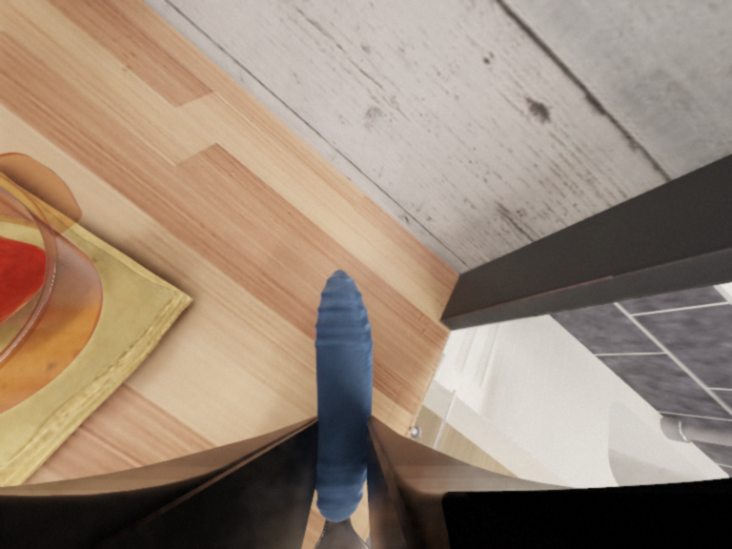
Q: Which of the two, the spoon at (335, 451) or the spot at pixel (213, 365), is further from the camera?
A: spot at pixel (213, 365)
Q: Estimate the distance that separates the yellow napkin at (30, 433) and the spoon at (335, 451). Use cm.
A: 10.3
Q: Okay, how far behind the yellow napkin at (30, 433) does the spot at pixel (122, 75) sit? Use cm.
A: 6.2
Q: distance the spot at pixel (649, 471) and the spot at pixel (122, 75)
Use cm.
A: 60.5
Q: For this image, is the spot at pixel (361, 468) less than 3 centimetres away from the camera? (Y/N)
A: N
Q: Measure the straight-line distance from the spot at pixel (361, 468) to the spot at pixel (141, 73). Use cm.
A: 24.2
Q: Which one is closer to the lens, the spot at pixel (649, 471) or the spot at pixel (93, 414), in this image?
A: spot at pixel (93, 414)
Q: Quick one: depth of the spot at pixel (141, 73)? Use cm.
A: 14.9
